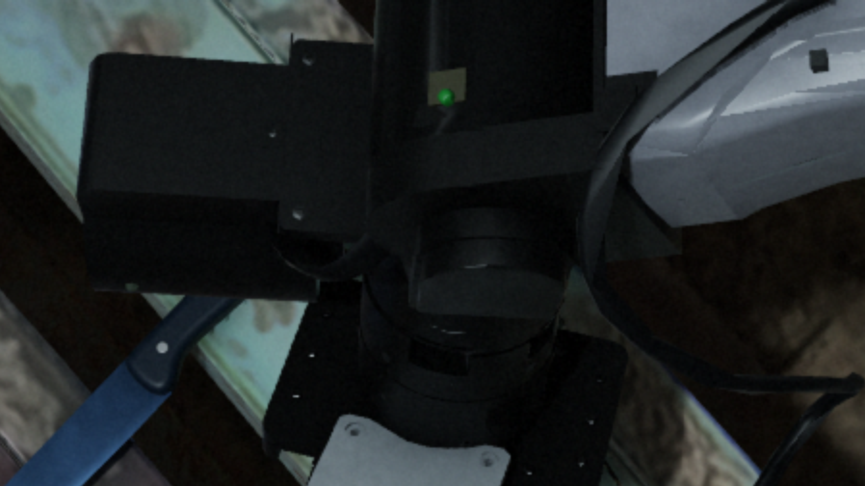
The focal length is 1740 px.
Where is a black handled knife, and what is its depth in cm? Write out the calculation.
Position in the image: (193, 321)
Opposite edges: (68, 418), (109, 457)
Size in the image = sqrt((109 - 68)^2 + (457 - 418)^2) = 57 px
Physical size: about 2.1 cm
Depth = focal length * physical size / size in the image = 1740 * 2.1 / 57 = 64.1 cm
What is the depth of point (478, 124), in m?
0.36
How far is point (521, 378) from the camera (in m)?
0.49
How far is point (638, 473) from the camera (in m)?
0.68
